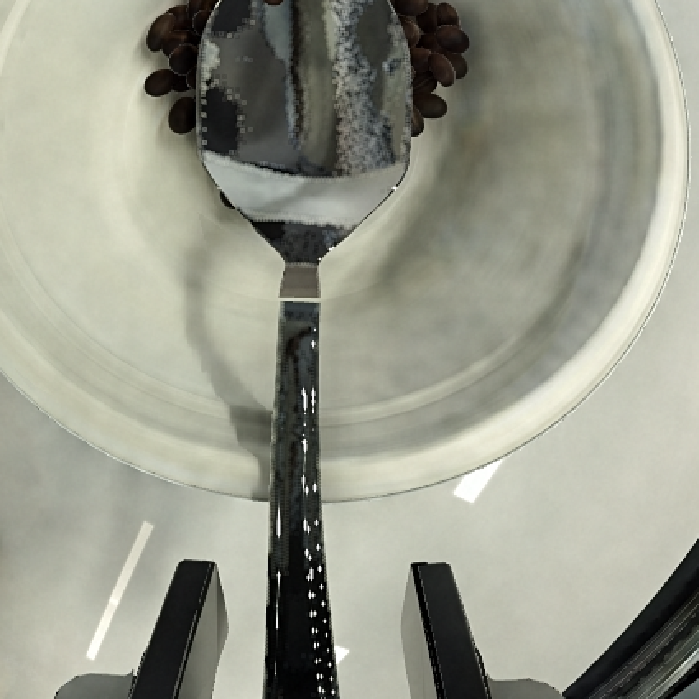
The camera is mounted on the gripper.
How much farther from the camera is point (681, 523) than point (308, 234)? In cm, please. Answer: Something like 6.7 cm.
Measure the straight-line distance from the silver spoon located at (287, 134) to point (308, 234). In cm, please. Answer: About 2.7 cm, straight-line.
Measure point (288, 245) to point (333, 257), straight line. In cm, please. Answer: Best guess: 3.7 cm.
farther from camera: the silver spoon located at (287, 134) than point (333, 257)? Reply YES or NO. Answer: NO
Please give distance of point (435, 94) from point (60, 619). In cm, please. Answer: About 23.5 cm apart.
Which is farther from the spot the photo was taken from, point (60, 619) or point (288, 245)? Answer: It's point (60, 619).
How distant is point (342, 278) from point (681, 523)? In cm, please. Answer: Approximately 17.4 cm.
